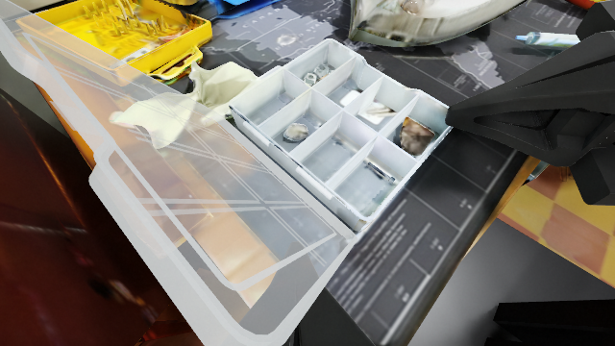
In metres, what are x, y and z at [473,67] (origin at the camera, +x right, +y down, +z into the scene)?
(0.161, -0.102, 0.239)

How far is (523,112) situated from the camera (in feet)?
0.554

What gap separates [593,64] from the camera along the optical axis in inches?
4.89

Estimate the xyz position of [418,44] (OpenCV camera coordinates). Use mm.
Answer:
(107, -124, 238)

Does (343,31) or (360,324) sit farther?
(343,31)

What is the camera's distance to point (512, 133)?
0.521 feet

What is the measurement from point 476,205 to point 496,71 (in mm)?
152

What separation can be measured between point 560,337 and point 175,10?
833 mm

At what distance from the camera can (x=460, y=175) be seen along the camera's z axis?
18.0cm

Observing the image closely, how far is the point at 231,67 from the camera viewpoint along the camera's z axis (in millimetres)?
209

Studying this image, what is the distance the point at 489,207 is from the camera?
0.169m

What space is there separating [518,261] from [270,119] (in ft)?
2.789

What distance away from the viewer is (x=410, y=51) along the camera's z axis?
0.249m

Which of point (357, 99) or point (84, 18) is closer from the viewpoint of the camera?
point (357, 99)

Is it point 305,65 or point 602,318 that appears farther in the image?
point 602,318

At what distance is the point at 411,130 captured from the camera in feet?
0.610

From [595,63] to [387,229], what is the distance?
135 millimetres
